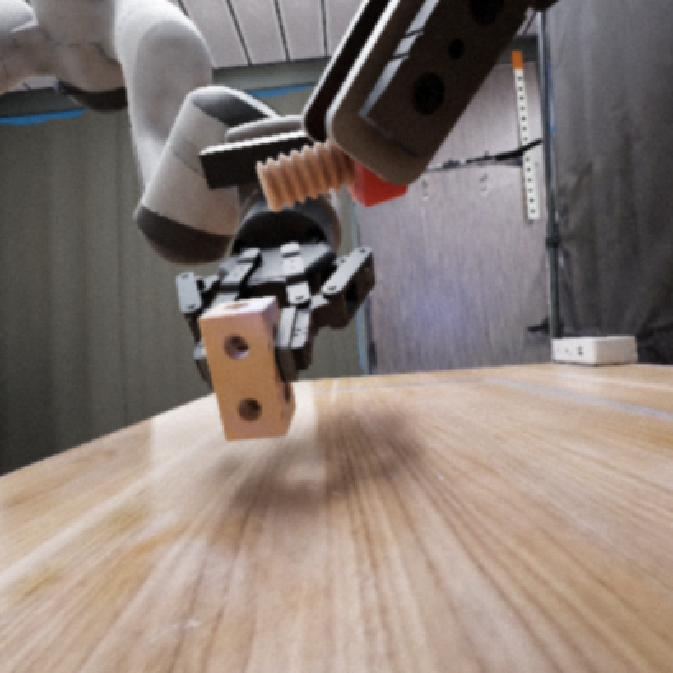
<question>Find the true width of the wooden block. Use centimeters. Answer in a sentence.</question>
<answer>I'd estimate 3.0 centimeters.</answer>
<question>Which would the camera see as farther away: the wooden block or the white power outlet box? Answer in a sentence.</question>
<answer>I'd go with the white power outlet box.</answer>
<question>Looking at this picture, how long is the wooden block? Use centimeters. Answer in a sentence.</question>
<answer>That's around 6.6 centimeters.</answer>
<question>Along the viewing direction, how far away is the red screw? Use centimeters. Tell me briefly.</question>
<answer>About 9.3 centimeters.</answer>
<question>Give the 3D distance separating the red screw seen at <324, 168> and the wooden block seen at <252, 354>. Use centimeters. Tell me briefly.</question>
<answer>Best guess: 10.7 centimeters.</answer>
